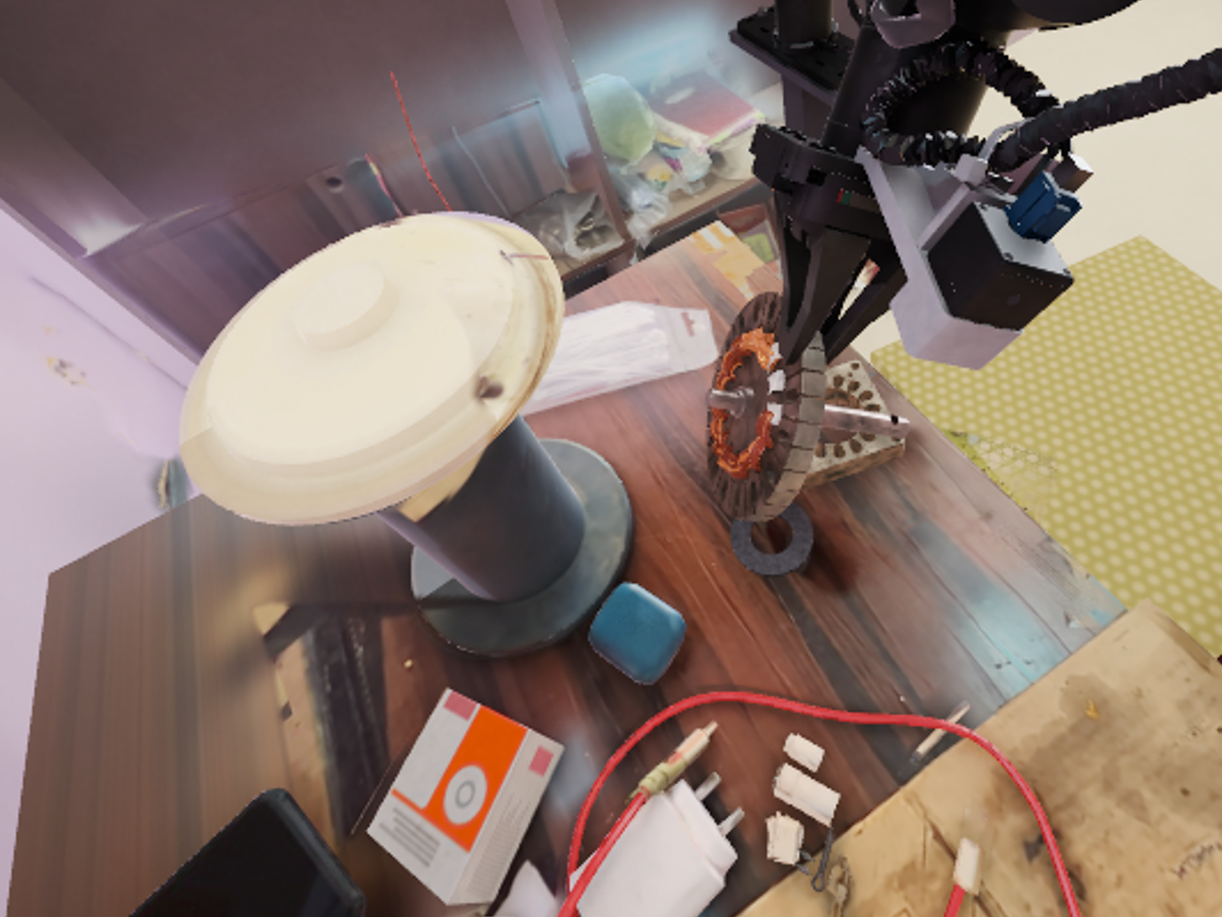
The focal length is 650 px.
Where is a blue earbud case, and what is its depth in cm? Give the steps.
Position in the image: (651, 630)
Edges: (600, 609), (672, 657)
Apparent size = √((672 − 600)² + (657 − 609)²) = 87 px
True size ≈ 5.0 cm
Depth = focal length × true size ÷ apparent size = 650 × 5.0 ÷ 87 = 37.4 cm
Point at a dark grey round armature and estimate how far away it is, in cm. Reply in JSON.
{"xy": [766, 410], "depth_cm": 33.3}
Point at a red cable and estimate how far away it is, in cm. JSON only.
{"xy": [1064, 883], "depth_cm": 28.2}
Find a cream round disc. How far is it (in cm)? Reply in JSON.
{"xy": [341, 382], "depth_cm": 25.9}
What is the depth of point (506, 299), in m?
0.28
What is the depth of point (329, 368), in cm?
26.4
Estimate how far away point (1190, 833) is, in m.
0.29
